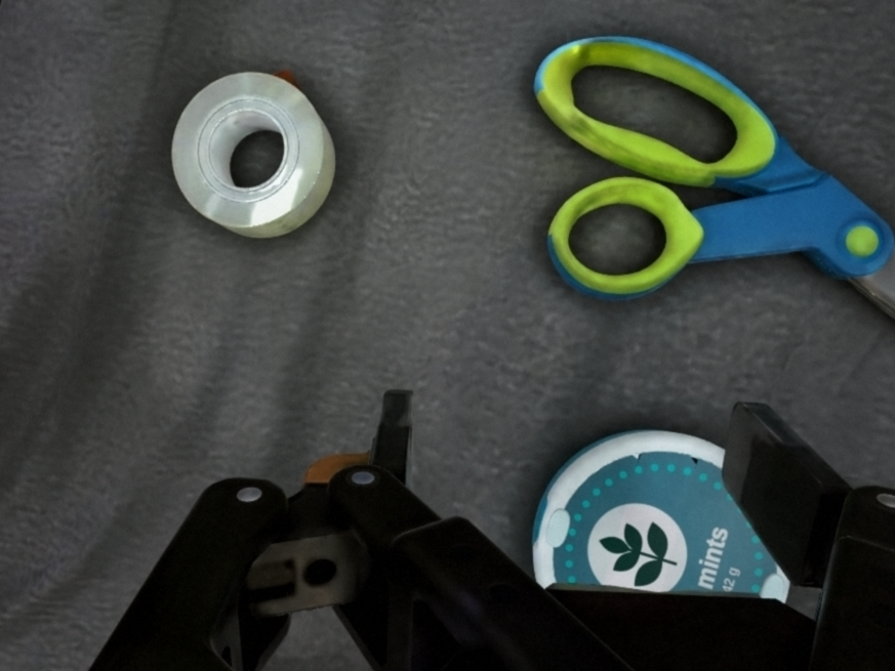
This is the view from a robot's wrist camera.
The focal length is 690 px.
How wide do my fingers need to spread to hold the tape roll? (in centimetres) 5.3 centimetres
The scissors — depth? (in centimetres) 22.2 centimetres
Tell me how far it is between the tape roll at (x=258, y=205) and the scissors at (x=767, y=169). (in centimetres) 16.6 centimetres
